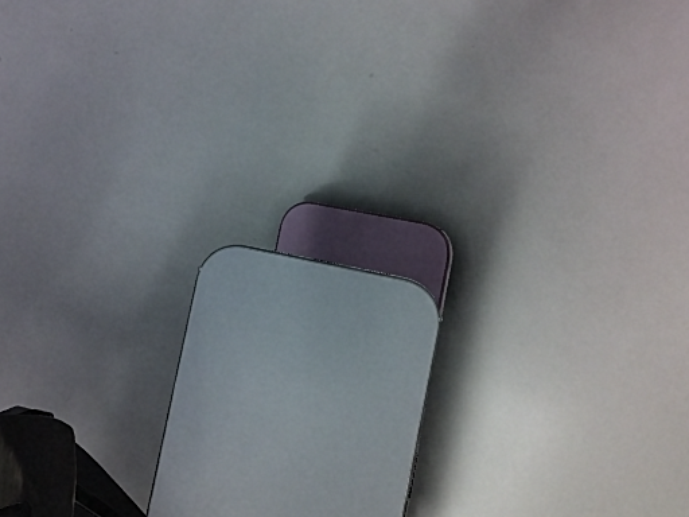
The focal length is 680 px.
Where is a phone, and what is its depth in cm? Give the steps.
Pixel: (318, 424)
Edge pixels: (173, 384), (419, 433)
Size in the image = √((419 - 173)² + (433 - 384)²) = 251 px
True size ≈ 7.1 cm
Depth = focal length × true size / size in the image = 680 × 7.1 / 251 = 19.2 cm
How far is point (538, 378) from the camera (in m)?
0.261
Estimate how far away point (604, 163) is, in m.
0.261
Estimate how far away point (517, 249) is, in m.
0.267
